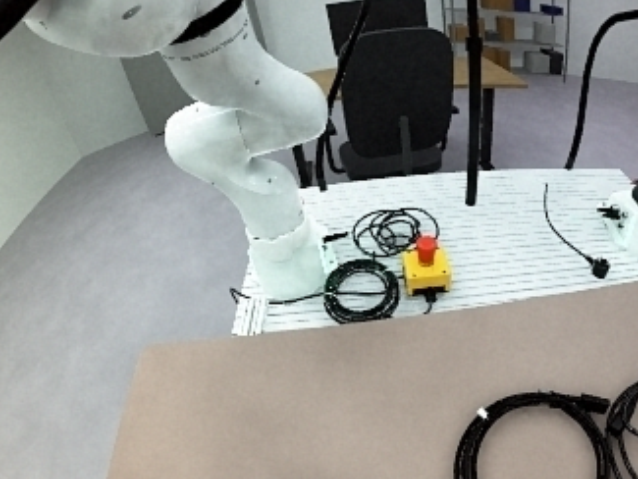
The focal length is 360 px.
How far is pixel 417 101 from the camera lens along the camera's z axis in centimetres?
136.5

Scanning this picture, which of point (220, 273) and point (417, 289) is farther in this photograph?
point (220, 273)

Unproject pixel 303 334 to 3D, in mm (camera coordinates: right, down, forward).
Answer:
(-21, 125, 469)

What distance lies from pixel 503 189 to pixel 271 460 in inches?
32.51

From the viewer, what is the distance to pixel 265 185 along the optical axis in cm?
56.8

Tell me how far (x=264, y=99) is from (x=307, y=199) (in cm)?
52.7

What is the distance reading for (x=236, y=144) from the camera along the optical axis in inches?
20.10

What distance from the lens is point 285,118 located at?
0.48 m

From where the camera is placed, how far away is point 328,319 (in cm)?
64.7

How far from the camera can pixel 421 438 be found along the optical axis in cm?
32.8

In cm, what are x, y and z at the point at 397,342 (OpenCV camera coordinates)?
(9.7, 12.6, 42.9)

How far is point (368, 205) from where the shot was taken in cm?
89.5

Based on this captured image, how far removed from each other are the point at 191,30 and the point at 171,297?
6.211 ft

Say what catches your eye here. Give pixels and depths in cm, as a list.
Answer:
- emergency stop button (432,264): 62.2 cm

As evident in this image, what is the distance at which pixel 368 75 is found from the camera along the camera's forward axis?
4.137 ft

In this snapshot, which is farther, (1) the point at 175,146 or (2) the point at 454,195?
(2) the point at 454,195

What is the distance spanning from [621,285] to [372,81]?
1.12 m

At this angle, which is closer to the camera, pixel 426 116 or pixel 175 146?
pixel 175 146
